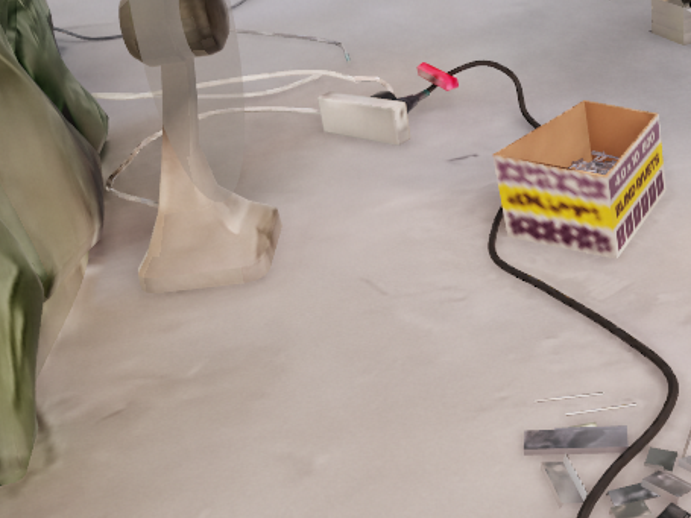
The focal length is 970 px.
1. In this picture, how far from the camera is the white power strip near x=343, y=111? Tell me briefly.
The camera is 1145 millimetres from the white power strip near x=343, y=111.
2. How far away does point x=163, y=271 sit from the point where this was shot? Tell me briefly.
Estimated at 892 millimetres.
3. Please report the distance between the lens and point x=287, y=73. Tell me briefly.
It's 1258 millimetres away.
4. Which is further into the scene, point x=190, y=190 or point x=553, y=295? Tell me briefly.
That's point x=190, y=190.
